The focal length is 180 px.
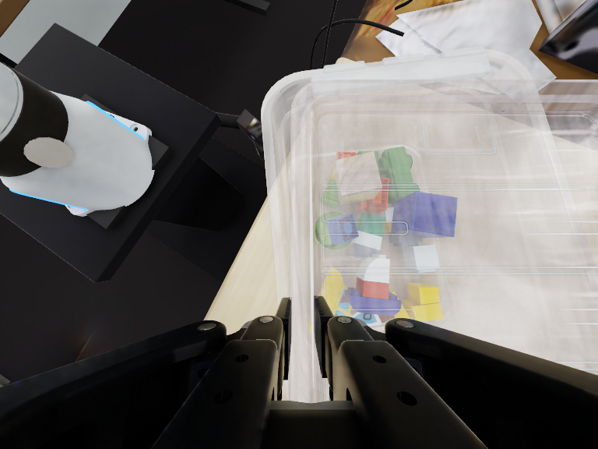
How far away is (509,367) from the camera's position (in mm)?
37

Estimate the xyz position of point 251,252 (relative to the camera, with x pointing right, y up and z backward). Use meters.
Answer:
(-0.082, -0.047, -0.300)

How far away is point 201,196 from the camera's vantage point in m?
0.716

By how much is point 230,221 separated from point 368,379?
1091 millimetres

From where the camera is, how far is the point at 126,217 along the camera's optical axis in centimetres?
30.5

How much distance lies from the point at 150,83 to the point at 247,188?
0.722 m

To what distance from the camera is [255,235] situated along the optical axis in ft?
0.997

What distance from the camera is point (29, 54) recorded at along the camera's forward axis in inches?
14.09

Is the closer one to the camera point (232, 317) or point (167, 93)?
point (232, 317)

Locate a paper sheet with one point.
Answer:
(508, 20)

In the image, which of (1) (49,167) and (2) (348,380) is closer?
(2) (348,380)

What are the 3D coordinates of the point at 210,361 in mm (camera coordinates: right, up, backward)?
(-25, -39, -50)

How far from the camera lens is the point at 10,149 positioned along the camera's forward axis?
174 millimetres

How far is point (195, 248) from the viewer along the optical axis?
3.352 feet

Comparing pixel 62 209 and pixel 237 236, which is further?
pixel 237 236

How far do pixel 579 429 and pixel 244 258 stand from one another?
0.304m

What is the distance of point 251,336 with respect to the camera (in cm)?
5.1

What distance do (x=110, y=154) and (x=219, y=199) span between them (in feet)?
2.008
